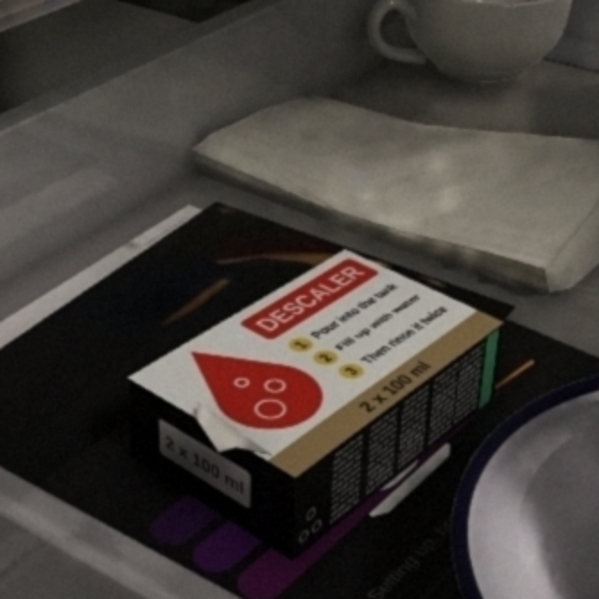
**Question:** What depth does the camera see the white cup at [440, 0] at?
**Answer:** 693 mm

**Question:** What depth does the camera see the spot at [273, 51] at?
**Answer:** 663 mm

**Question:** What depth does the camera see the spot at [293, 578] at?
**Answer:** 398 mm

**Question:** What depth does the camera see the spot at [29, 78] at?
**Answer:** 1124 mm

**Question:** What depth does the camera see the spot at [126, 253] at?
**Answer:** 571 mm

**Question:** What depth does the camera see the spot at [237, 253] at?
**Answer:** 562 mm

**Question:** What is the distance between the camera and the spot at [173, 368]?
**Answer:** 428 mm

